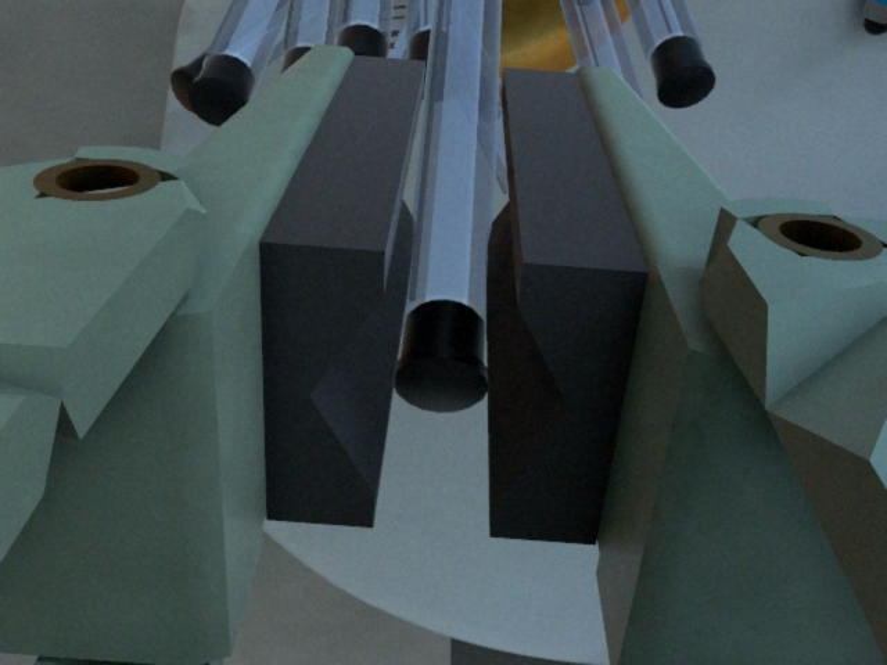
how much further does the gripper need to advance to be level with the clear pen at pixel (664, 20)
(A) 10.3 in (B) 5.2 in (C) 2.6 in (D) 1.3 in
(C) 2.6 in
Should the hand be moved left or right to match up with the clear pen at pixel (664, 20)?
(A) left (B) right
(B) right
